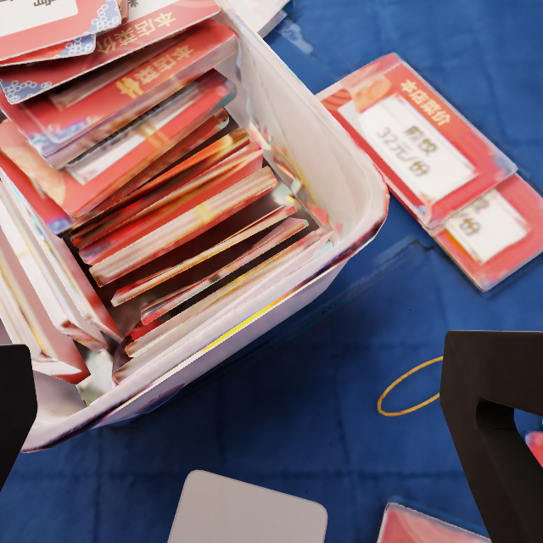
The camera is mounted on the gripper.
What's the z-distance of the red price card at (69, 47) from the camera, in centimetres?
16.9 centimetres

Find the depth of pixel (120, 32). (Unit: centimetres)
18.5 centimetres

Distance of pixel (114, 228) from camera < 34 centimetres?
Yep

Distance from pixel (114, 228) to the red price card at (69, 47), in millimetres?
67 millimetres

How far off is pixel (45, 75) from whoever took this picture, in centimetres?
17.9 centimetres

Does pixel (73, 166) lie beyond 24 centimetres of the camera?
Nope

